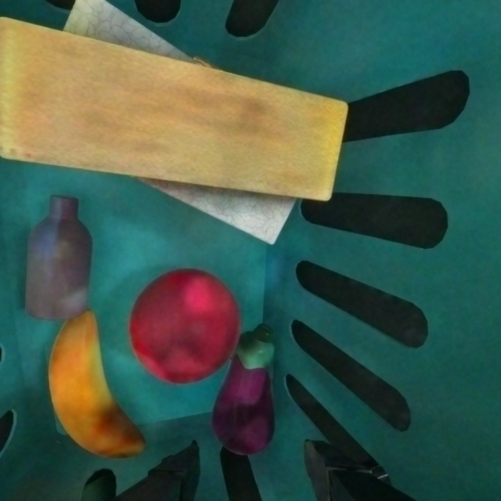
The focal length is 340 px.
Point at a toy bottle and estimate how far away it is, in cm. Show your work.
Pixel: (55, 248)
Edge pixels: (54, 320), (64, 195)
Span in pixels = sqrt((64 - 54)^2 + (320 - 195)^2) = 125 px
Actual span: about 4.6 cm
Distance from the camera = focal length * actual span / span in pixels = 340 * 4.6 / 125 = 12.5 cm
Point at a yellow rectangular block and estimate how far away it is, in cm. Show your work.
Pixel: (61, 106)
Edge pixels: (152, 178), (175, 59)
Span in pixels = sqrt((175 - 152)^2 + (178 - 59)^2) = 121 px
Actual span: about 2.5 cm
Distance from the camera = focal length * actual span / span in pixels = 340 * 2.5 / 121 = 7.0 cm
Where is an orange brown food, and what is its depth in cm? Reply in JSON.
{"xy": [87, 386], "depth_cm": 13.5}
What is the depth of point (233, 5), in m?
0.138
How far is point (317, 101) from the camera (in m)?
0.082
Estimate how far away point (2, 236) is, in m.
0.127
